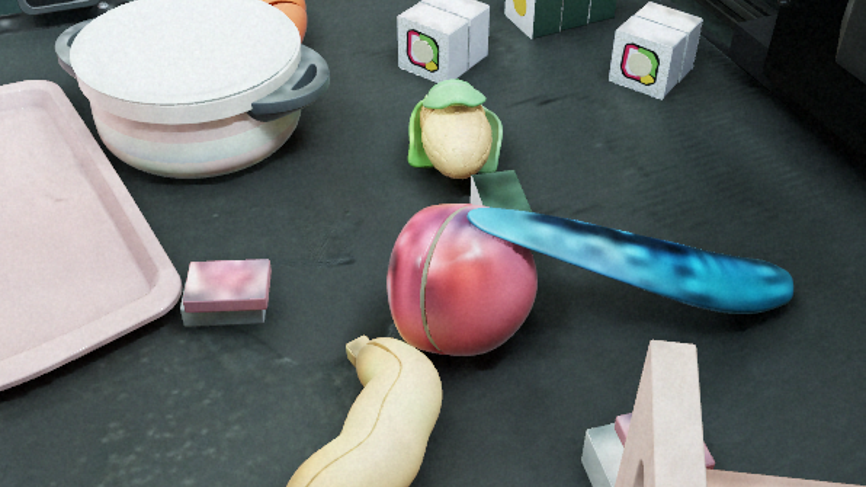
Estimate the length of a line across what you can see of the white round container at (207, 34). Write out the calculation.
True span ≈ 11.5 cm
Edge pixels: (71, 48), (296, 48)
Span in pixels = 296 - 71 = 225 px
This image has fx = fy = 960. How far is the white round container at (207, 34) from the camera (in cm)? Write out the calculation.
Depth = focal length · true span / span in pixels = 960 · 11.5 / 225 = 49.1 cm
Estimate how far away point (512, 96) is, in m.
0.587
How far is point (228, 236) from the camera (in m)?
0.479
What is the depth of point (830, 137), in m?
0.549
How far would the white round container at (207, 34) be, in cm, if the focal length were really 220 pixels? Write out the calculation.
Depth = focal length · true span / span in pixels = 220 · 11.5 / 225 = 11.2 cm
